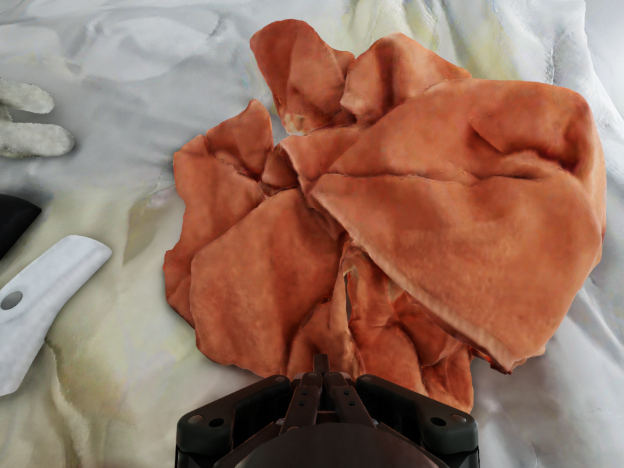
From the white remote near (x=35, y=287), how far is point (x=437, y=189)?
approx. 13.2 inches
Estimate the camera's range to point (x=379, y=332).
approx. 8.1 inches
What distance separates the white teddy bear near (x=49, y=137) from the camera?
approx. 11.1 inches
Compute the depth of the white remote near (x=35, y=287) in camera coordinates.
approx. 8.1 inches
